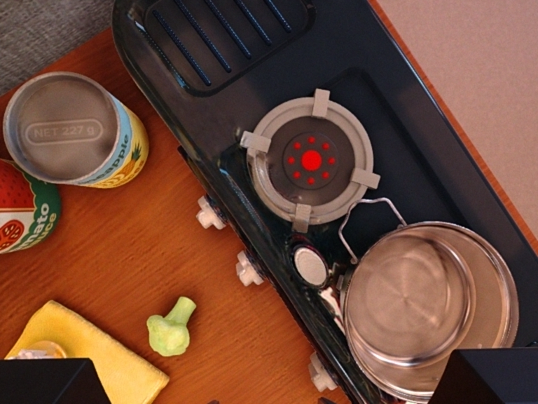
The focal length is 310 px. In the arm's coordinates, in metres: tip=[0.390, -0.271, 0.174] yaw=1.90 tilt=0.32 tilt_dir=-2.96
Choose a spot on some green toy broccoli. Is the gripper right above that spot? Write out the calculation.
Green toy broccoli: pixel (171, 329)
Where the gripper would land: (259, 318)
Gap right in the image ≈ -0.060 m
Gap up in the image ≈ 0.007 m (measured in the arm's xy plane; from this camera angle, the point appears below the landing spot)
Image right, in the arm's axes = (cos(yaw), sin(yaw)) = (cos(1.90), sin(1.90)) = (-0.323, 0.946)
Image up, in the arm's axes = (-sin(yaw), cos(yaw)) = (-0.946, -0.323)
Move = gap right × image right + gap up × image up = -0.060 × (-0.323, 0.946) + 0.007 × (-0.946, -0.323) = (0.013, -0.059) m
New position = tip + move = (0.390, -0.271) + (0.013, -0.059) = (0.403, -0.330) m
Distance to move = √(0.013² + (-0.059)²) = 0.060 m
Lined up (within 0.02 m)? 0.060 ≥ 0.02, so no
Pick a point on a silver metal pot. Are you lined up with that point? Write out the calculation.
Silver metal pot: pixel (389, 315)
Where the gripper would land: (259, 318)
Gap right in the image ≈ 0.081 m
Gap up in the image ≈ 0.017 m
Image right, in the arm's axes = (cos(yaw), sin(yaw)) = (cos(1.90), sin(1.90)) = (-0.323, 0.946)
Image up, in the arm's axes = (-sin(yaw), cos(yaw)) = (-0.946, -0.323)
Move = gap right × image right + gap up × image up = 0.081 × (-0.323, 0.946) + 0.017 × (-0.946, -0.323) = (-0.042, 0.071) m
New position = tip + move = (0.390, -0.271) + (-0.042, 0.071) = (0.348, -0.200) m
Distance to move = √((-0.042)² + 0.071²) = 0.082 m
Lined up (within 0.02 m)? 0.082 ≥ 0.02, so no
